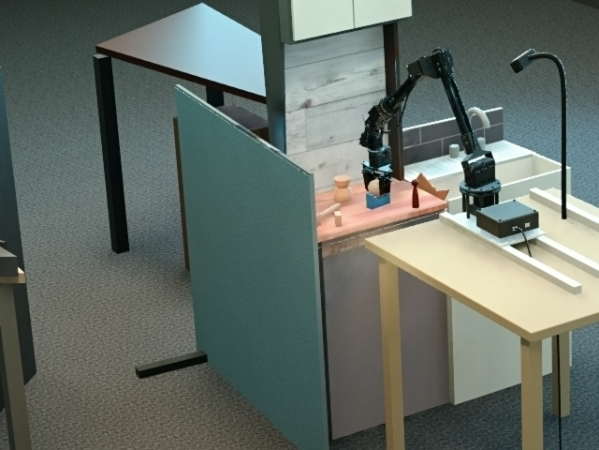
distance from camera to the beige container located at (344, 195)? A rough figure will do. Write numbers in words. four hundred fifty-three centimetres
distance from camera to the surface at (483, 416)? A rough figure will do. Write numbers in words. four hundred sixty-three centimetres
distance from camera to the surface at (299, 346)? A rough figure will do. Write numbers in words. four hundred thirty-nine centimetres
distance from camera to the blue block located at (370, 201)? A rough figure will do. Write numbers in words. four hundred forty-eight centimetres
distance from camera to the surface at (535, 210)? A rough figure will do. Write numbers in words. four hundred thirteen centimetres
distance from camera to the surface at (294, 344)? A rough figure will do. Write numbers in words. four hundred forty-two centimetres
Tell me the distance from the viewpoint to the surface at (524, 412). A rough figure will do. Write numbers in words. three hundred eighty-four centimetres
